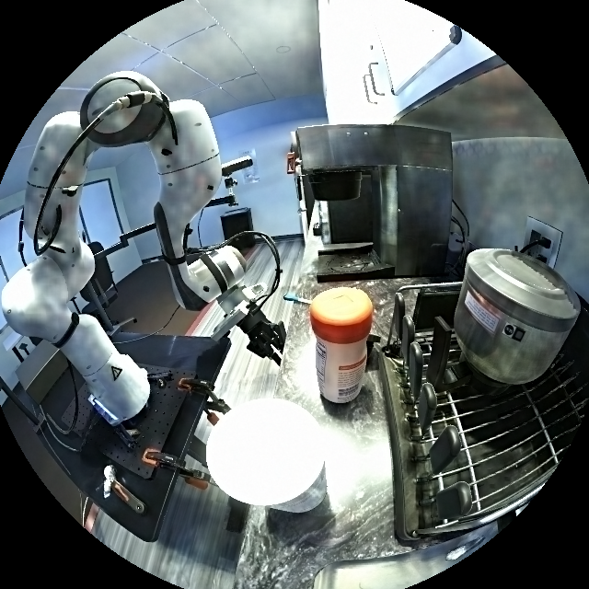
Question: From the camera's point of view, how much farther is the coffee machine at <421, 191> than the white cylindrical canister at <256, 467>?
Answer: About 37.1 centimeters.

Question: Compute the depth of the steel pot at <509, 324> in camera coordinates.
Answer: 12.6 centimeters or so.

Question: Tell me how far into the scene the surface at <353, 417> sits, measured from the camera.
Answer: Maybe 28.1 centimeters.

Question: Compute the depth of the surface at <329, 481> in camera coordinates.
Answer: The depth is 20.1 centimeters.

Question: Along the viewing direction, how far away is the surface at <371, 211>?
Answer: It's 83.9 centimeters away.

